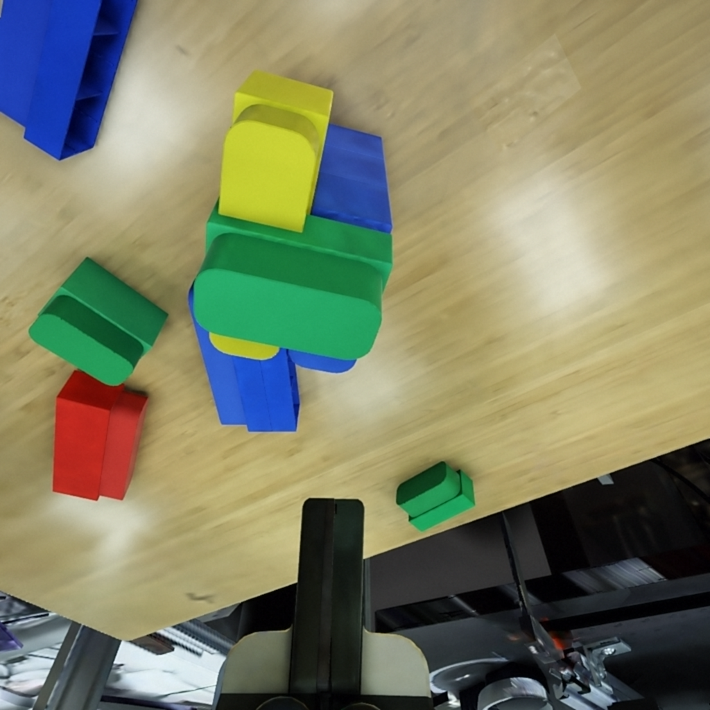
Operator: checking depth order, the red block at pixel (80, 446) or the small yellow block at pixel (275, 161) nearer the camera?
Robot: The small yellow block
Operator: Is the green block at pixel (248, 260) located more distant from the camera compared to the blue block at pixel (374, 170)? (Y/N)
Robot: N
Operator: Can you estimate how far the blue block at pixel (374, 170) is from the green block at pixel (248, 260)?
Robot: 10.4cm
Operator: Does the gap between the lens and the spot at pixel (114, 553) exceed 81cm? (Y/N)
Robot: N
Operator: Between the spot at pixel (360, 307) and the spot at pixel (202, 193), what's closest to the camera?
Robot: The spot at pixel (360, 307)
